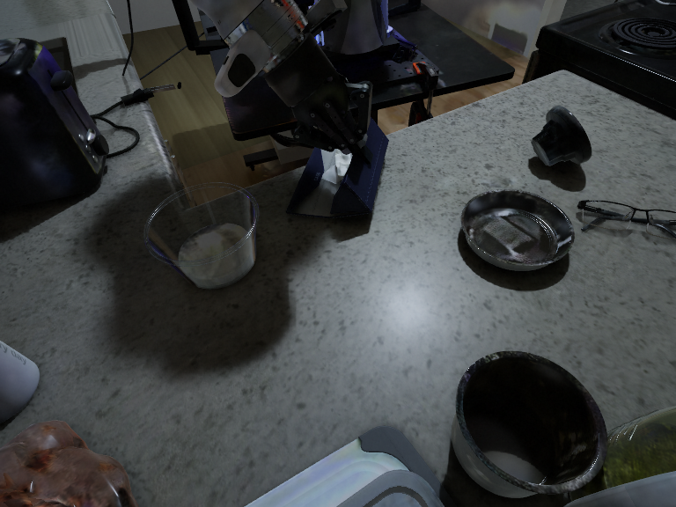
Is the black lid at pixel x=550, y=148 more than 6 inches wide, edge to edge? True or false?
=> false
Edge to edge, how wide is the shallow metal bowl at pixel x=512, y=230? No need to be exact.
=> 5 inches
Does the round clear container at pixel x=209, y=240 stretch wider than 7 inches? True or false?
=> false
